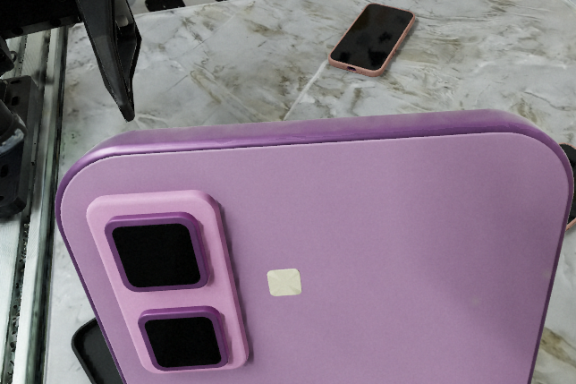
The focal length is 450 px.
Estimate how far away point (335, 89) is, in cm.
55.4
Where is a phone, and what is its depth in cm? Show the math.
Pixel: (429, 251)
Edge pixels: (82, 285), (553, 285)
Span in pixels = 553 - 82 = 471 px
Real span ≈ 7.1 cm
Distance from the camera = focal length * real span / span in pixels = 450 * 7.1 / 471 = 6.8 cm
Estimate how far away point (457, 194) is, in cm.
6.1
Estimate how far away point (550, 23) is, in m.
0.65
